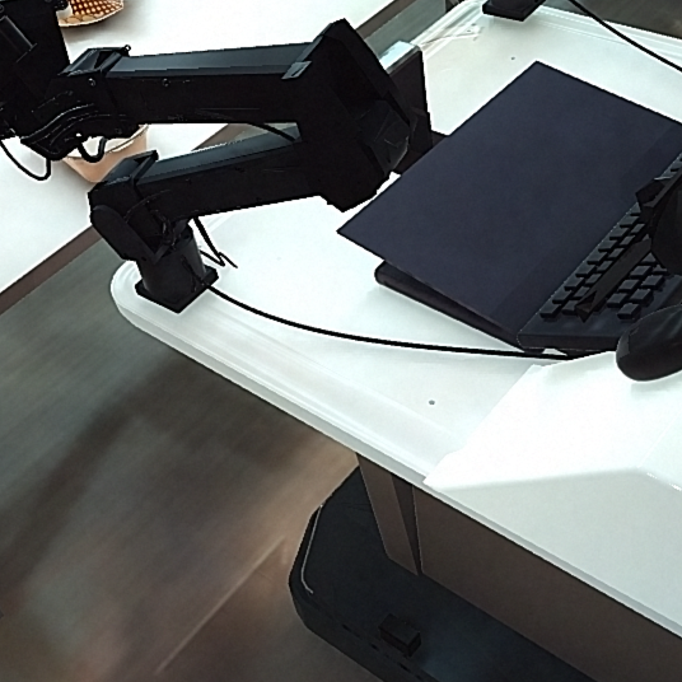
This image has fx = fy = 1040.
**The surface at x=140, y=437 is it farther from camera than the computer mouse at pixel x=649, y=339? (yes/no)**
yes

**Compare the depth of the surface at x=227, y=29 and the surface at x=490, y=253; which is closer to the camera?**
the surface at x=490, y=253

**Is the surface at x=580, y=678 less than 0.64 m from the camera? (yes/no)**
no

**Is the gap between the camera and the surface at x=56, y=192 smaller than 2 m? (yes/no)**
yes

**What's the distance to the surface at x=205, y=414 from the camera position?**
around 1.91 m

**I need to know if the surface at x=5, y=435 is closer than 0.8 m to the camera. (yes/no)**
no

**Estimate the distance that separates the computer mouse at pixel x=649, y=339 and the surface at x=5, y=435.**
around 1.49 m

